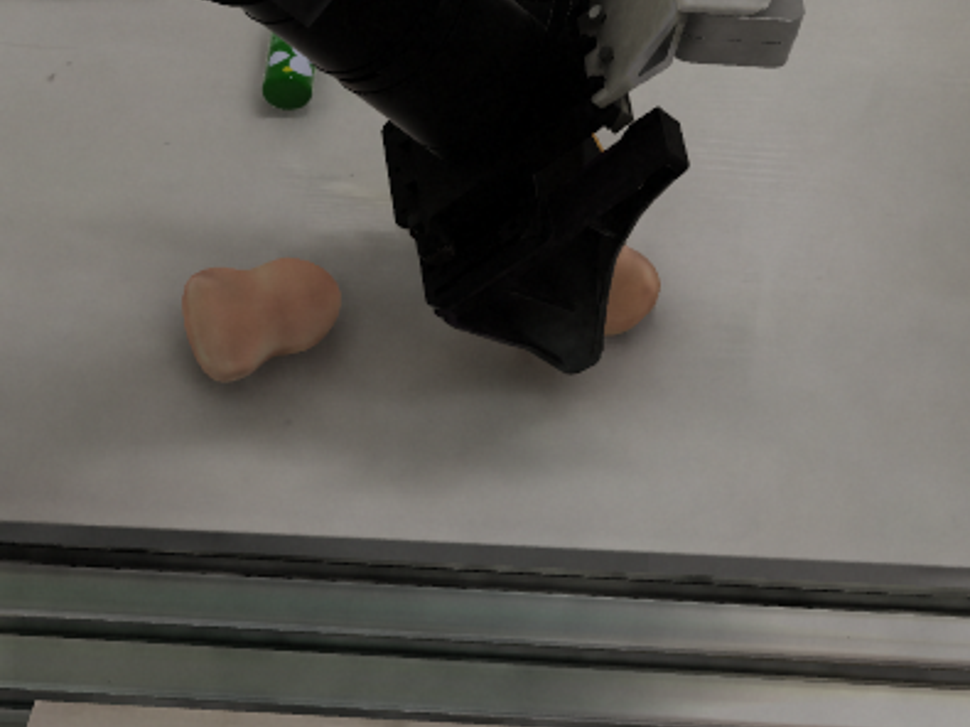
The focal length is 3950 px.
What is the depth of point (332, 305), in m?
1.408
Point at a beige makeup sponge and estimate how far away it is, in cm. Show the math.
Location: (219, 337)
Endpoints: (186, 336), (338, 285)
Apparent size = √((338 − 186)² + (336 − 285)²) = 160 px
Physical size ≈ 5.6 cm
Distance = focal length × physical size ÷ apparent size = 3950 × 5.6 ÷ 160 = 138.2 cm
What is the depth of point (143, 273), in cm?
144.7
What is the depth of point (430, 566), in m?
1.371
